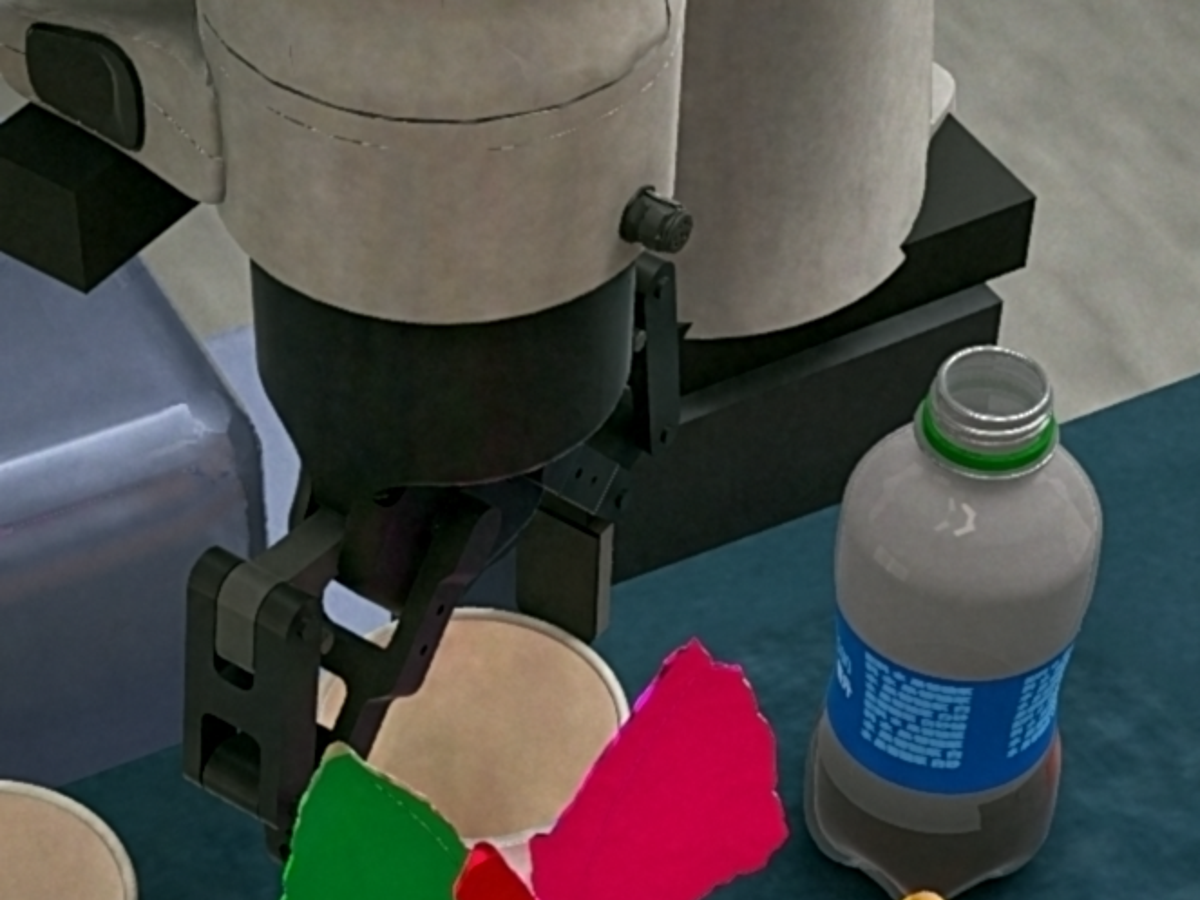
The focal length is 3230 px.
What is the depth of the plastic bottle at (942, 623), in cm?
75.1
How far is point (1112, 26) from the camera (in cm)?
232.4
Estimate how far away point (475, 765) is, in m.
0.788
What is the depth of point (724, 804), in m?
0.665
